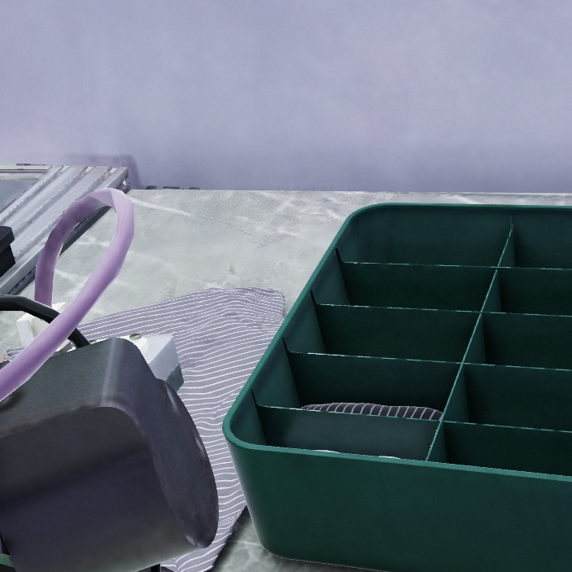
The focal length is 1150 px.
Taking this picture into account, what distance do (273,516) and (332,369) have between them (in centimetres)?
12.1

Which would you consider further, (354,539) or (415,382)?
(415,382)

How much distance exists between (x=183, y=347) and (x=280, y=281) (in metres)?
0.12

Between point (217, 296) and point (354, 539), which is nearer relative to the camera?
point (354, 539)

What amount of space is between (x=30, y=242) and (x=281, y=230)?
0.24m

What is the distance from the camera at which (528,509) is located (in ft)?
1.93

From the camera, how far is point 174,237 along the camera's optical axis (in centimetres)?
106.4

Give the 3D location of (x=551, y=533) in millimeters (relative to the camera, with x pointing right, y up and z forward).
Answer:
(137, -128, 591)

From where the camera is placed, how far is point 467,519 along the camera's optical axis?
605 mm

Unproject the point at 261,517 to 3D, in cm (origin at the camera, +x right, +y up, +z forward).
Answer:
(-1.4, -13.3, 65.8)

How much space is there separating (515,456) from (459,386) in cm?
6.2

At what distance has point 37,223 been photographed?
3.716ft

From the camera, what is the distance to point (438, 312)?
0.76 meters

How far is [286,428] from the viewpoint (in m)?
0.70

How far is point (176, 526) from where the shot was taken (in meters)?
0.34

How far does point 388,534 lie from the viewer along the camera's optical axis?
63.1cm

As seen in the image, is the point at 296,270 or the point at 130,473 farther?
the point at 296,270
